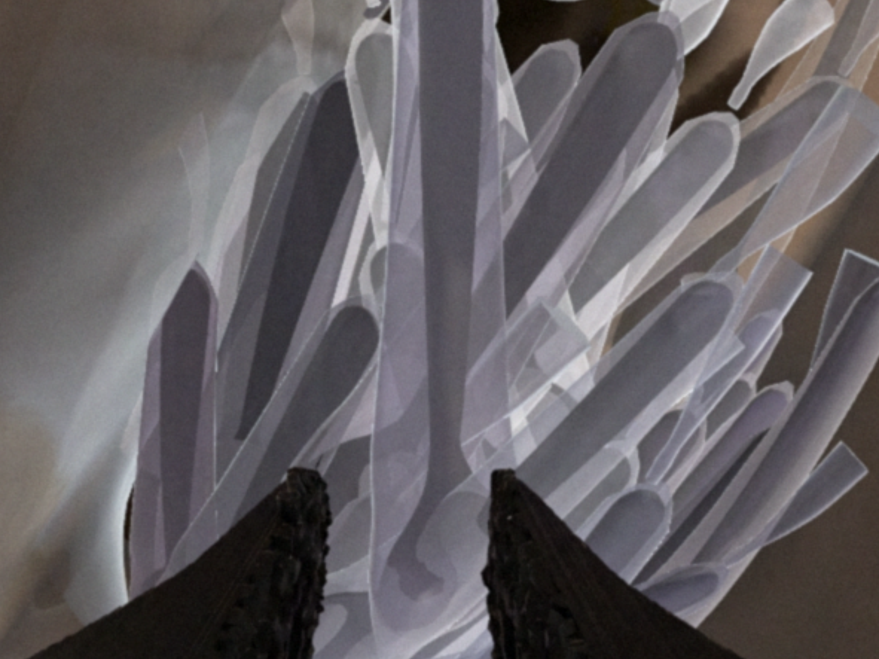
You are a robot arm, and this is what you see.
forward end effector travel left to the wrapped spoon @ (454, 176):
2.8 centimeters
